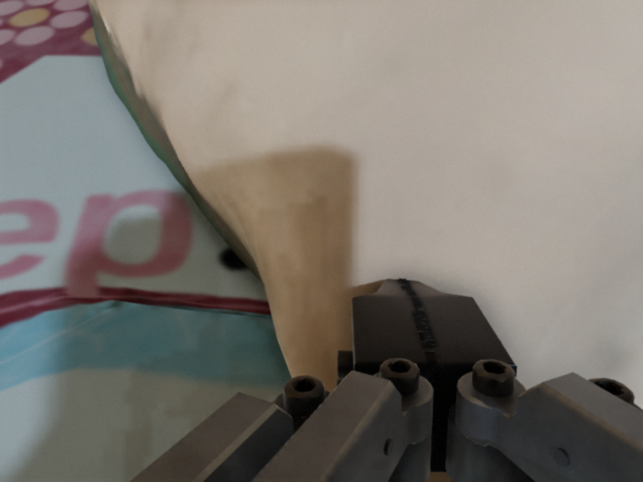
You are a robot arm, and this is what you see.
What's the camera's distance to the spot at x=87, y=464?
A. 146 mm
B. 255 mm

A

Compute the depth of the spot at x=448, y=88 in camera coordinates.
A. 119 mm
B. 44 mm
C. 196 mm
D. 72 mm

A

Work out whether the spot at x=191, y=285 or the spot at x=538, y=201 is the more distant one.
A. the spot at x=191, y=285
B. the spot at x=538, y=201

A

Give me the depth of the spot at x=33, y=323.
A. 176 mm
B. 83 mm
C. 39 mm
D. 19 mm

A

How far do you reckon the spot at x=538, y=201 is from the spot at x=424, y=307?
A. 61 mm
B. 37 mm

B

Give the range difference of the spot at x=433, y=273 relative to the spot at x=424, y=307. Give it in mm.

23 mm

How far is the spot at x=191, y=285 from the spot at x=87, y=464?
A. 33 mm
B. 67 mm

B

